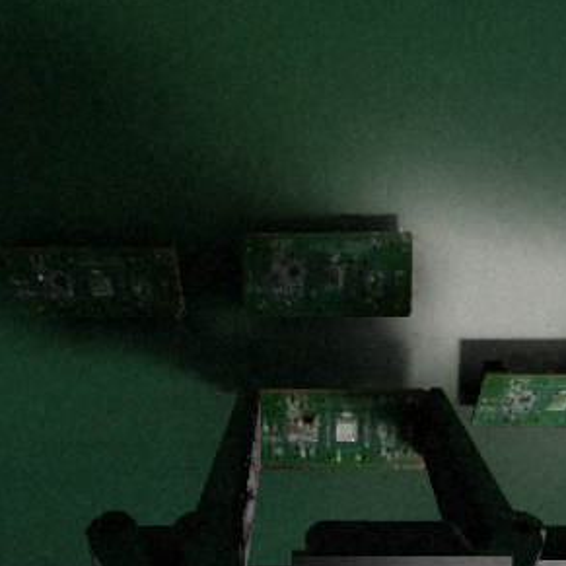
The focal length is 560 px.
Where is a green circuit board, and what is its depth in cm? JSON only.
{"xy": [312, 438], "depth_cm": 19.1}
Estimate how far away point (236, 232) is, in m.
0.195
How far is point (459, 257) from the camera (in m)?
0.198
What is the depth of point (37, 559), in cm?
25.8
